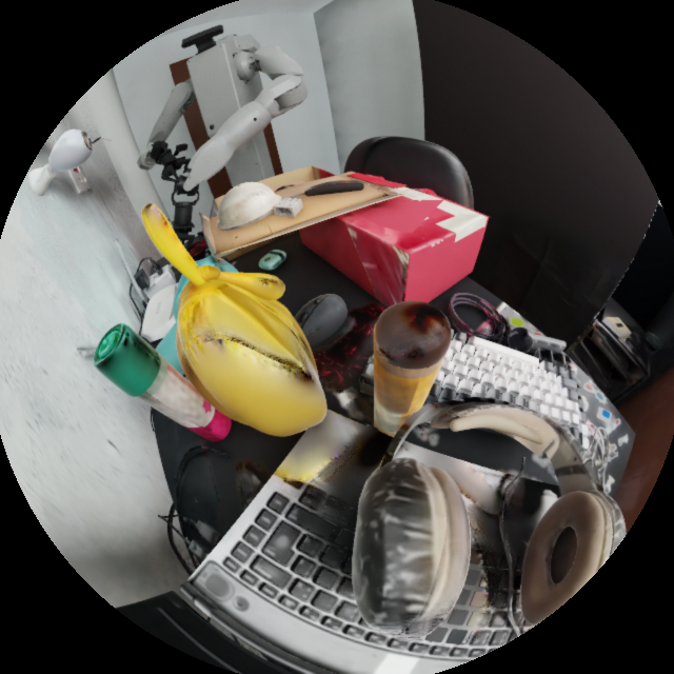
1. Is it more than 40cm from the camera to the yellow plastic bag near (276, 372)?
no
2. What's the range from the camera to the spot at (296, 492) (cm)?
18.0cm
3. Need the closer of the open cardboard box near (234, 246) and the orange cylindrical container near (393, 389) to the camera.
the orange cylindrical container
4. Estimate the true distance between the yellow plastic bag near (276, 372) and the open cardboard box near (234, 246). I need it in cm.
27.0cm
